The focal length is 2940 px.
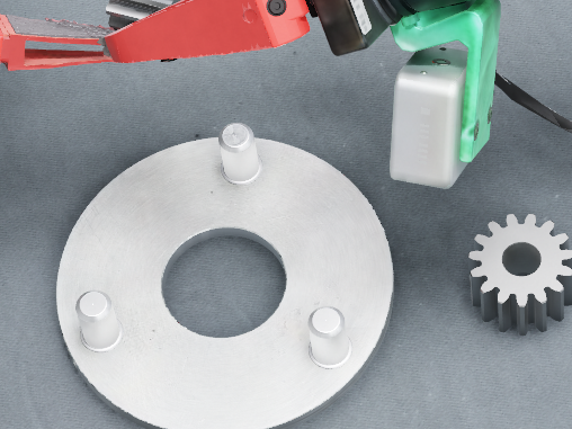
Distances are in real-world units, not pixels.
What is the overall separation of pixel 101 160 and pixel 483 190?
161 mm

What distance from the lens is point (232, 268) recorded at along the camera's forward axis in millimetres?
1204

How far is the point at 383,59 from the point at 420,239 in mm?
89

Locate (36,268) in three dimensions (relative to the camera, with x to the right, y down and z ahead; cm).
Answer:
(-10.3, 2.2, 121.2)

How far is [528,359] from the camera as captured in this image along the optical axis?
1.173 m

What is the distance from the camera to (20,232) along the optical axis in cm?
122.1

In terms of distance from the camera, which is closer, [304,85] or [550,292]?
[550,292]

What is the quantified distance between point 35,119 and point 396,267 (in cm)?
17.1

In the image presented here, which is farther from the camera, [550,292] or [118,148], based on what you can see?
[118,148]

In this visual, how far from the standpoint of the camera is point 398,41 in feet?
3.488

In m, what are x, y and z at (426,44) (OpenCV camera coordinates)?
(0.051, -0.061, 1.060)

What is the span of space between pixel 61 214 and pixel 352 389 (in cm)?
14.8

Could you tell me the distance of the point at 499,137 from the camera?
1.224m

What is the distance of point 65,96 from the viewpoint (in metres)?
1.252

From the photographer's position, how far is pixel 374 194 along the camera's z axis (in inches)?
47.86

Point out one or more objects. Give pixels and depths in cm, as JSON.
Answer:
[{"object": "silver carrier plate", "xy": [293, 369], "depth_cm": 117.0}, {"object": "planetary gear", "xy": [560, 266], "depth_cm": 116.3}]

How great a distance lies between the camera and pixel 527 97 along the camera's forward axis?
116.2 cm
